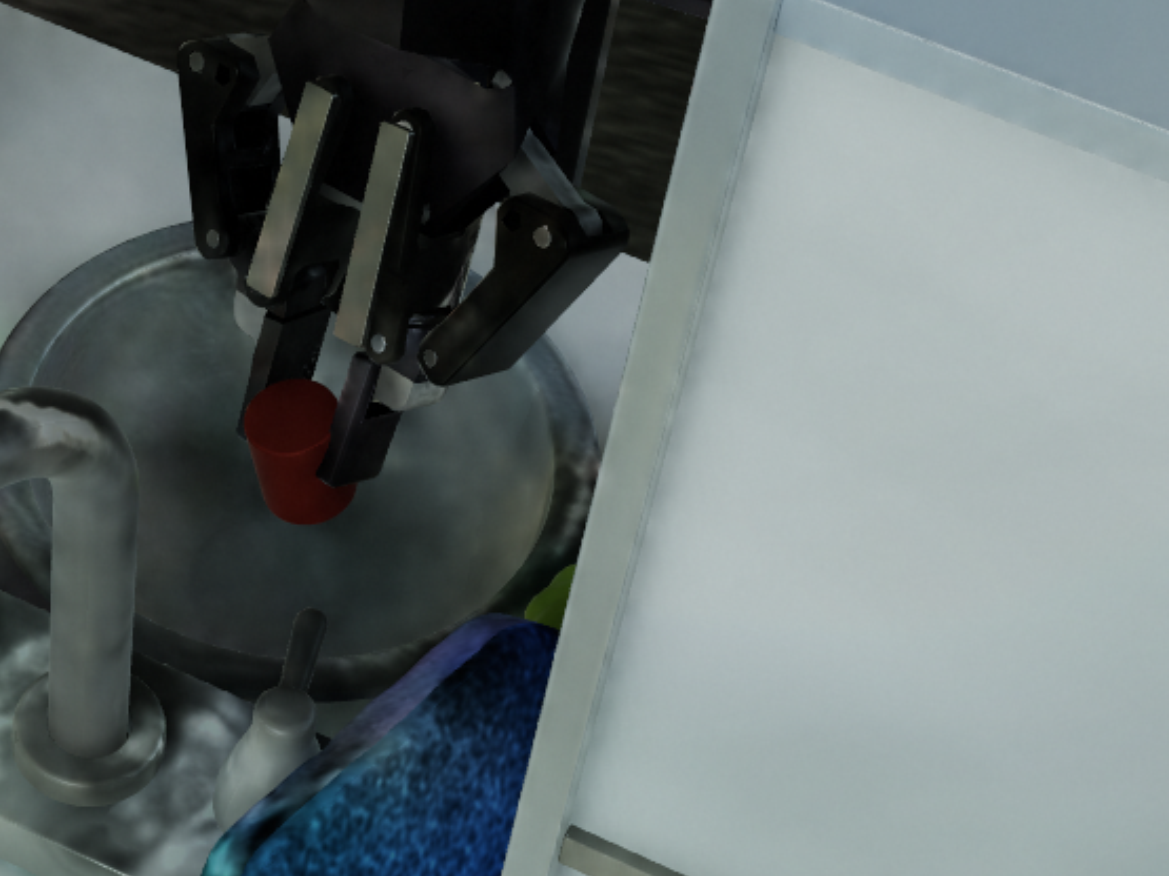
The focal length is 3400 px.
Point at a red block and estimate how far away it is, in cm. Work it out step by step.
Pixel: (276, 445)
Endpoints: (282, 381), (317, 523)
Size in pixels = √((317 - 282)² + (523 - 381)²) = 146 px
Physical size ≈ 4.0 cm
Depth = focal length × physical size / size in pixels = 3400 × 4.0 / 146 = 93.2 cm
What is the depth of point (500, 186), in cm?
86.2
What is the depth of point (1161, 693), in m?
0.550
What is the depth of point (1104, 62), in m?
0.479
